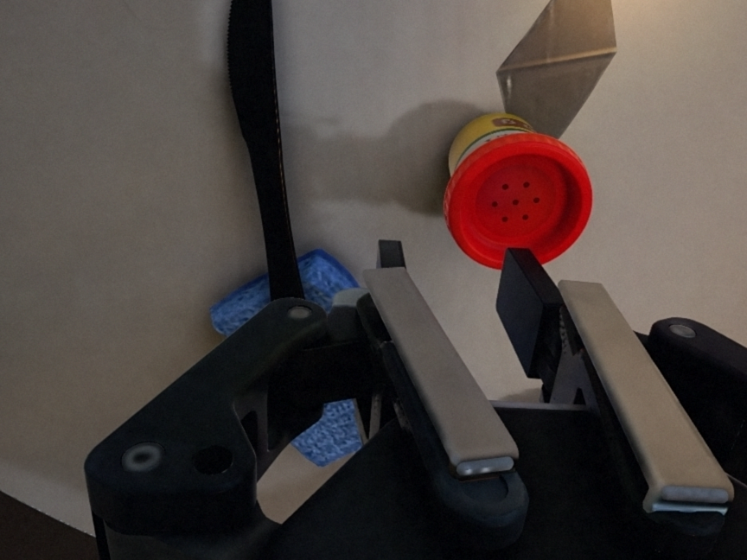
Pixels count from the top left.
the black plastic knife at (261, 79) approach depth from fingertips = 3.1in
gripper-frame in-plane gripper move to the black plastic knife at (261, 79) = left: 2.6in, up: 1.9in
